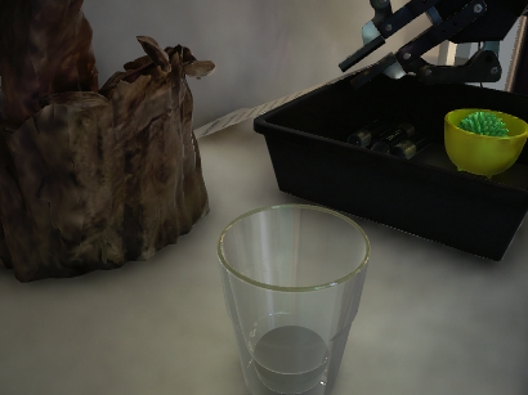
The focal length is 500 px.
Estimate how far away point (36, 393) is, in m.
0.184
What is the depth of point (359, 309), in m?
0.234
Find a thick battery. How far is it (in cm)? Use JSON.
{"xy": [362, 134], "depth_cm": 38.7}
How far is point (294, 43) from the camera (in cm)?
53.6
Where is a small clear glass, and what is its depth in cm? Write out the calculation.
Pixel: (267, 290)
Endpoints: (224, 299), (360, 299)
Apparent size = 360 − 224 = 136 px
True size ≈ 4.4 cm
Distance from the camera = focal length × true size / apparent size = 500 × 4.4 / 136 = 16.2 cm
